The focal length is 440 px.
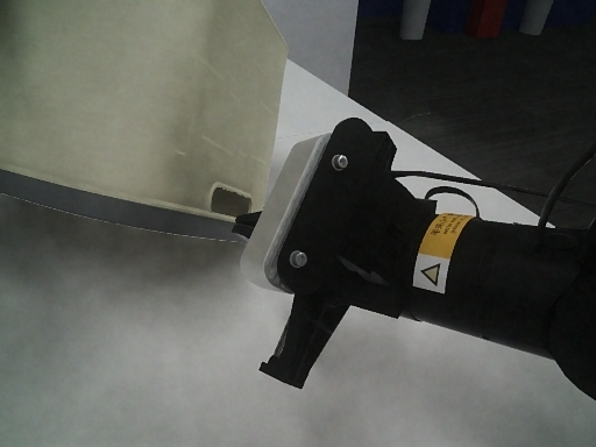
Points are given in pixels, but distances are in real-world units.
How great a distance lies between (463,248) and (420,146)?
579 millimetres

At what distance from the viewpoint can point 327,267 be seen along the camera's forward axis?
0.181 meters

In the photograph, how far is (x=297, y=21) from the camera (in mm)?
1327

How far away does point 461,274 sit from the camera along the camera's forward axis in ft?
0.629

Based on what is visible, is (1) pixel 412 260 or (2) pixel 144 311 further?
(2) pixel 144 311

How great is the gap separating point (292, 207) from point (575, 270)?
0.111 m

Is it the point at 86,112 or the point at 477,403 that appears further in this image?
the point at 477,403

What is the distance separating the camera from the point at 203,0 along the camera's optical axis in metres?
0.297

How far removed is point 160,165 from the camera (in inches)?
11.27

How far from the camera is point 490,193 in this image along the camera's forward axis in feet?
2.032

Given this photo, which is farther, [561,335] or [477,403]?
[477,403]

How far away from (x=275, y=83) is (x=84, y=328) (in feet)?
0.965

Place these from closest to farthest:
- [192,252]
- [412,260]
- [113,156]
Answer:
[412,260] → [113,156] → [192,252]

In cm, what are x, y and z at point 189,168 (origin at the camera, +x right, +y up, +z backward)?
(-7.6, 3.9, -30.6)

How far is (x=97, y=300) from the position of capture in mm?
418

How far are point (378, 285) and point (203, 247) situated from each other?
317mm

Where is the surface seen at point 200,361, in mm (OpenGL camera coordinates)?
(-82, -116, -367)

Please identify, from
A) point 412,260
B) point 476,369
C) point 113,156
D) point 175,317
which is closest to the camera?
point 412,260

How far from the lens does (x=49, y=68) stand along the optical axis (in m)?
0.291

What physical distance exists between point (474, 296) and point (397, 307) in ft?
0.120

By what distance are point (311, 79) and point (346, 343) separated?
76.4cm

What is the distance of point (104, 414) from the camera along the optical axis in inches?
12.79

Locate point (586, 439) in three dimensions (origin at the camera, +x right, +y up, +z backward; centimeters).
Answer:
(21.5, -16.1, -32.6)
